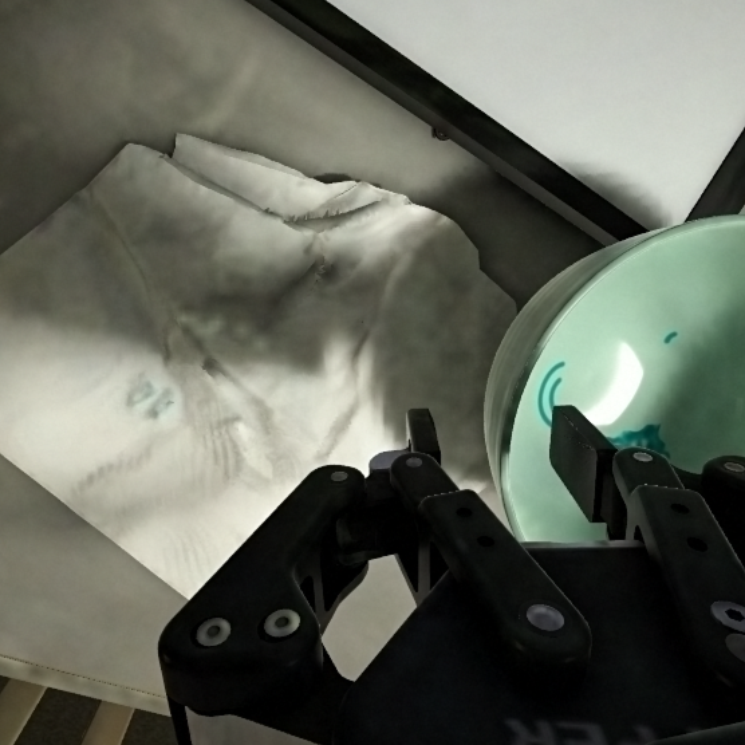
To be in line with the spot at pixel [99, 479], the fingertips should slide 16.0 cm left.
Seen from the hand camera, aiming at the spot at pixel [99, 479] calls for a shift down.
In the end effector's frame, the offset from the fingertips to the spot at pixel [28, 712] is 26.7 cm left, 24.0 cm down and 8.4 cm forward.
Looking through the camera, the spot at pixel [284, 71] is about 18.8 cm away.
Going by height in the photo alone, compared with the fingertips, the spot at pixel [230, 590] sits lower.
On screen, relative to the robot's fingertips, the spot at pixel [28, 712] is lower.
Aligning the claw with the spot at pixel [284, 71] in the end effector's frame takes 7.4 cm left and 12.3 cm up.
